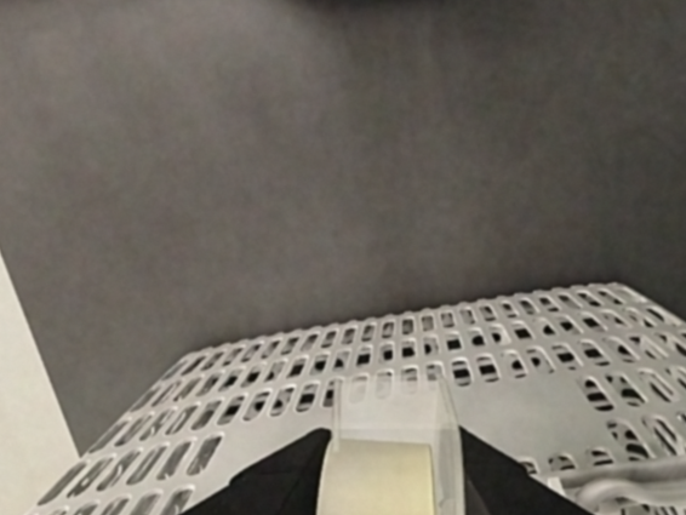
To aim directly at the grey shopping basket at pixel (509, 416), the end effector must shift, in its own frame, down.
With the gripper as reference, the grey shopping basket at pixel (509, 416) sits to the right.
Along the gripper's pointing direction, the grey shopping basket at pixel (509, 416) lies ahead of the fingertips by 15.5cm.
